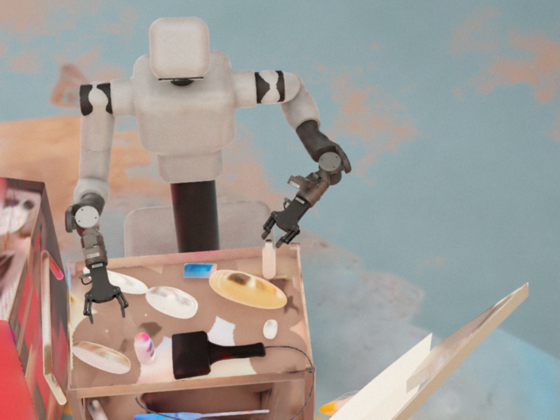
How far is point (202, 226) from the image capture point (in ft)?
13.869

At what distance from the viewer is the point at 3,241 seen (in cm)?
377.4

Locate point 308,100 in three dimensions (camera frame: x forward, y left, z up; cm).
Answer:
(405.2, -8.0, 30.6)

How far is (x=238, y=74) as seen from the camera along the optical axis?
380.4cm

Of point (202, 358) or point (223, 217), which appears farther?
point (223, 217)

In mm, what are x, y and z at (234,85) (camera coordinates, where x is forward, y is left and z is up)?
(3787, 118, 326)

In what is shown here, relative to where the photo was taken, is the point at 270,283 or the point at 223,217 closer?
the point at 270,283

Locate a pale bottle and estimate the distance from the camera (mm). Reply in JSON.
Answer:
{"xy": [269, 248], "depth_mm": 3856}

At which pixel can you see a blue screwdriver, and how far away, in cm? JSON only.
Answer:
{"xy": [190, 417], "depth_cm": 403.5}

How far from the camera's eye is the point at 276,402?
408.2cm

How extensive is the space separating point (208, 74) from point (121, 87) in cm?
22.9

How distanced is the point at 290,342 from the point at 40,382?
2.384ft

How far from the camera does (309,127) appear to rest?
4.001 meters

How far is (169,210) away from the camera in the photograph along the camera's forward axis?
469.2 centimetres

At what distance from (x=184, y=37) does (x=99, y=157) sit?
1.604 ft

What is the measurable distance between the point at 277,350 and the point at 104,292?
0.508 metres

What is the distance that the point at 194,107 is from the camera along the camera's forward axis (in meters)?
3.748

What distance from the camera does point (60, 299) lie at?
4.204m

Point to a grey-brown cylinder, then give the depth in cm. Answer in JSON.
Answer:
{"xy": [99, 413], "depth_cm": 402.8}

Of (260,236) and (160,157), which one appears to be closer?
(160,157)

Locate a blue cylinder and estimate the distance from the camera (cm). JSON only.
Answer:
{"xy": [209, 267], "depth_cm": 394.0}
